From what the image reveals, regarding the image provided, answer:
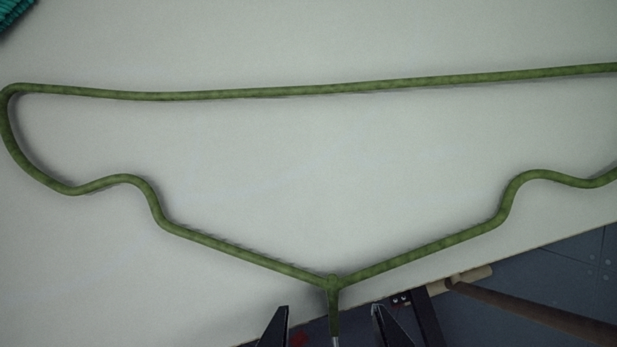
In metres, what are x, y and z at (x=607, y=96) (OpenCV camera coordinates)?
(0.137, -0.035, 0.140)

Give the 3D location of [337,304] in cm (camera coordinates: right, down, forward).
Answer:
(1.1, 5.1, 11.9)

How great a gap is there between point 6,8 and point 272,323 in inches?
7.34

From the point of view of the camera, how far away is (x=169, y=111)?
0.463 feet

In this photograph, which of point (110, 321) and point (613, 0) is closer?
point (110, 321)

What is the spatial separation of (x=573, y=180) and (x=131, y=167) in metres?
0.189

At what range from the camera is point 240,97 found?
5.44 inches

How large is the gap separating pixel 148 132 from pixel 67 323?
0.084 metres

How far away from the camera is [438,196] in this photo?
13.2 centimetres

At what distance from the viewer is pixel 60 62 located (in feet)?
0.482

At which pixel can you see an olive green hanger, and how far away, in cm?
(504, 208), 12.6 cm

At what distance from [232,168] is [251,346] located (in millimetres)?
854

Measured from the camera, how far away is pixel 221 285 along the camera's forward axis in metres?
0.126

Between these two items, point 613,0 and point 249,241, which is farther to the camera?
point 613,0

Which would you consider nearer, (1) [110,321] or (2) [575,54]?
(1) [110,321]

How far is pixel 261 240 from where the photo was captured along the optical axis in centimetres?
12.9

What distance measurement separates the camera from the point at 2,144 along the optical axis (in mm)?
139

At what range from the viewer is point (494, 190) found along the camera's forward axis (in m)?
0.132
